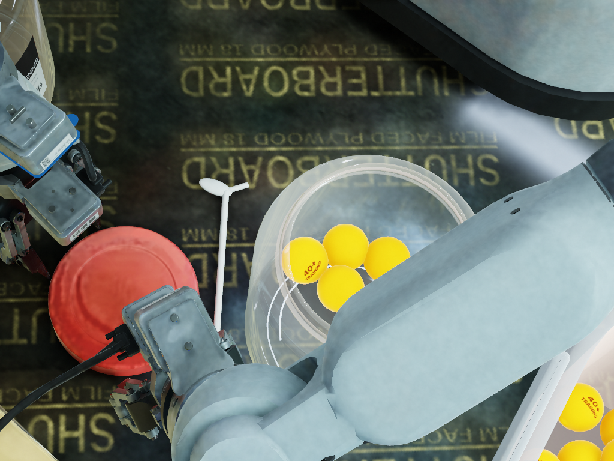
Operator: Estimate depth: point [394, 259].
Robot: 972 mm
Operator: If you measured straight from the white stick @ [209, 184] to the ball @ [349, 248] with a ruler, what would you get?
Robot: 144 mm
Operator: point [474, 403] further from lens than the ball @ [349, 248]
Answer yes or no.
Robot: No
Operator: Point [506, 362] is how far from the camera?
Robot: 589 mm
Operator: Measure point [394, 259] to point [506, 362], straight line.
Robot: 386 mm
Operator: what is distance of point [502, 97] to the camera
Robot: 1025 mm
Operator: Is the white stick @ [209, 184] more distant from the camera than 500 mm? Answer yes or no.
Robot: Yes
